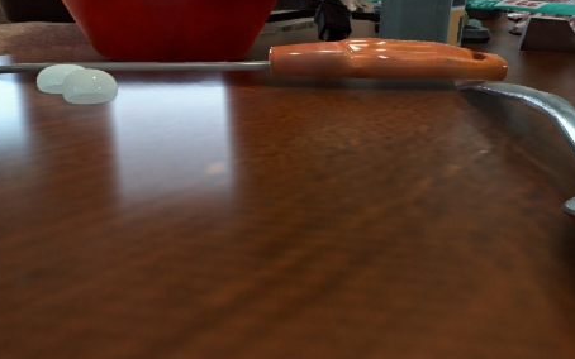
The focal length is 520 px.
| the point at [110, 187] depth value | 106 mm. |
| the point at [537, 86] depth value | 227 mm. |
| the point at [137, 13] depth value | 218 mm. |
| the point at [429, 196] depth value | 108 mm. |
